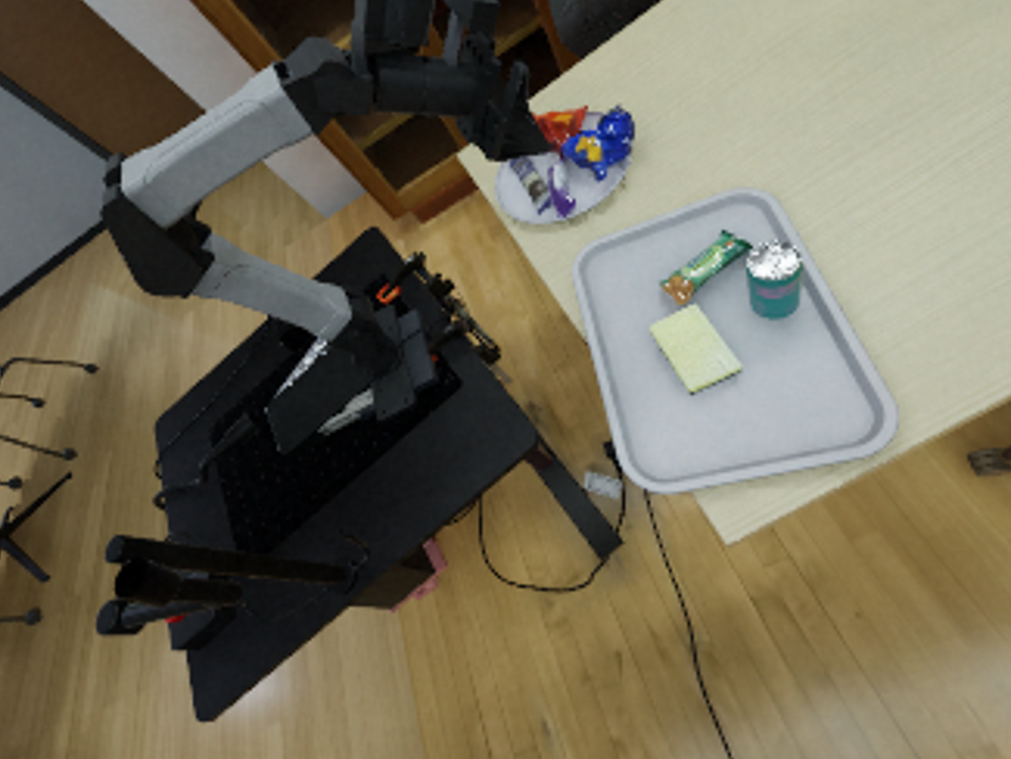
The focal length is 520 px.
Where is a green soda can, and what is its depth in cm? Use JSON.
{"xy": [766, 262], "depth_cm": 62.1}
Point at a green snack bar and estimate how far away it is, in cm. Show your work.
Location: (698, 275)
Edge pixels: (667, 295), (740, 239)
Apparent size = √((740 - 667)² + (295 - 239)²) = 92 px
Physical size ≈ 12.4 cm
Distance from the camera = focal length · physical size / apparent size = 520 · 12.4 / 92 = 70.1 cm
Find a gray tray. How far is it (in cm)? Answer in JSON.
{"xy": [825, 393], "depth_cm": 62.1}
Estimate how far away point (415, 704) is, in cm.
136.9
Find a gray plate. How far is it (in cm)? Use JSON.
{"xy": [595, 194], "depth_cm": 92.9}
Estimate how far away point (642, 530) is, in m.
1.30
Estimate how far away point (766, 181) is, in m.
0.79
